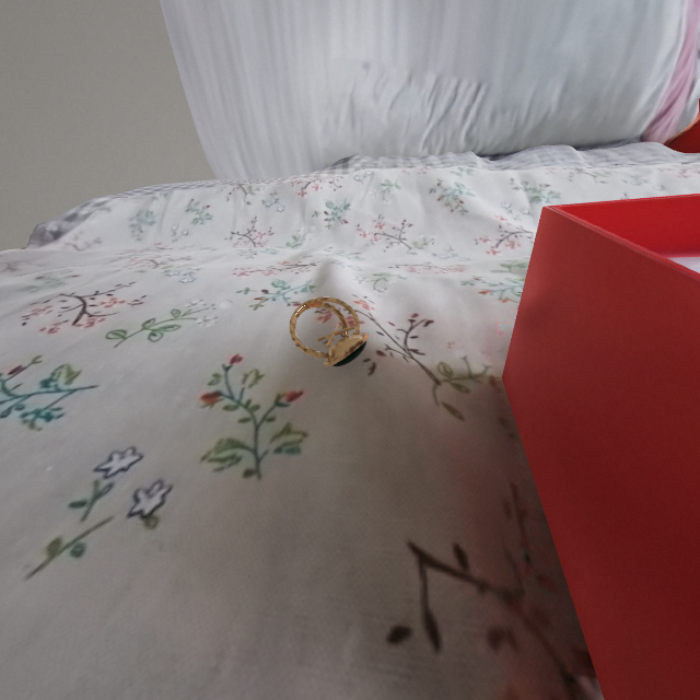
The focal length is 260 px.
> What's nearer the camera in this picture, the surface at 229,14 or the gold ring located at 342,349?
gold ring located at 342,349
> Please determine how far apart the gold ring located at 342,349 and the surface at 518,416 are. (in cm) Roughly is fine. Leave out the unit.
6
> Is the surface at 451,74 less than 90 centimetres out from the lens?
Yes.
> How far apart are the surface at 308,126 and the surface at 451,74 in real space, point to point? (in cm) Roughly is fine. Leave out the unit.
27
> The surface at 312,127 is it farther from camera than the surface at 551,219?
Yes.
